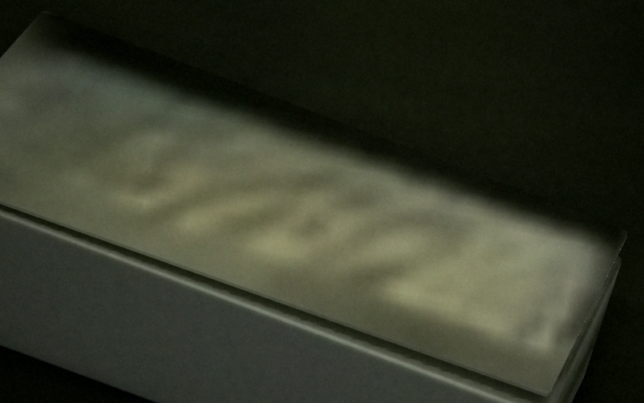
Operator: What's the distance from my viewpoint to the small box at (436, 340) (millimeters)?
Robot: 445mm
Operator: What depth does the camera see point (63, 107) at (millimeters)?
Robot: 476mm
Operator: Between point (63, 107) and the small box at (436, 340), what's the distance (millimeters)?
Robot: 86mm
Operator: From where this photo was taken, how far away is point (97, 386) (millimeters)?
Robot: 491mm
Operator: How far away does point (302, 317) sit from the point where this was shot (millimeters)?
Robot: 454mm
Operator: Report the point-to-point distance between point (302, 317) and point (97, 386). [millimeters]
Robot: 56mm
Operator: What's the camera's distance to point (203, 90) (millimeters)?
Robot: 480mm
